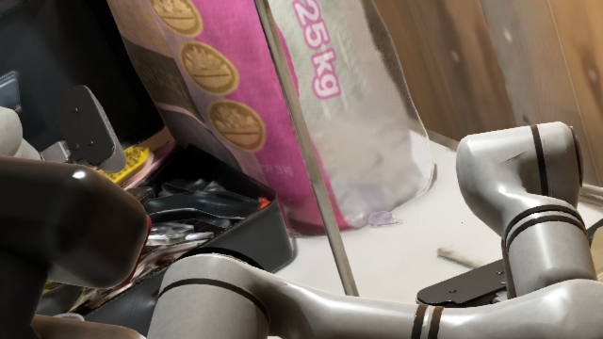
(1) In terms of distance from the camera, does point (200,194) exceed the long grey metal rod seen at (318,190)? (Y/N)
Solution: Y.
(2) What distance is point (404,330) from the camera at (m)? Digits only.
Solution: 1.59
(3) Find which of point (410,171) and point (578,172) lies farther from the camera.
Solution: point (410,171)
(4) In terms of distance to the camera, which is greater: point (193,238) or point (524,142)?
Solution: point (193,238)
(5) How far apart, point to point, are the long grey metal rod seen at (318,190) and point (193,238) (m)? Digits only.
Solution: 0.54
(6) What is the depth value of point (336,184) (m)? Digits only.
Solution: 2.65
